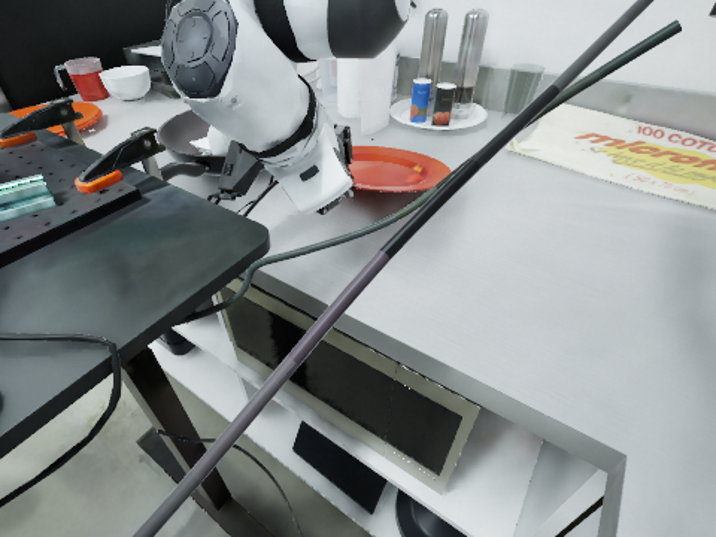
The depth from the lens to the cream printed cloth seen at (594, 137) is 85.8 cm.
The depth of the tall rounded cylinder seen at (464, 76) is 88.5 cm.
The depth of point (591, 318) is 47.0 cm.
